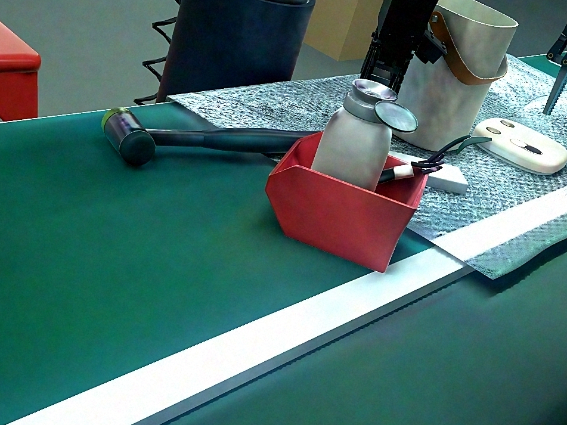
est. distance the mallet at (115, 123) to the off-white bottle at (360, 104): 224 millimetres
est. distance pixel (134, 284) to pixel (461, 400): 251 millimetres
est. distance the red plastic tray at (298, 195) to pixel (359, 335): 131 millimetres
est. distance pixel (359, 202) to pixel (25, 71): 1097 millimetres
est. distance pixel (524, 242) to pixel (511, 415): 277 millimetres
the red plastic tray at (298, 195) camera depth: 787 millimetres
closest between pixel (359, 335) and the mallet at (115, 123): pixel (359, 335)
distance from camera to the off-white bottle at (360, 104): 764 millimetres
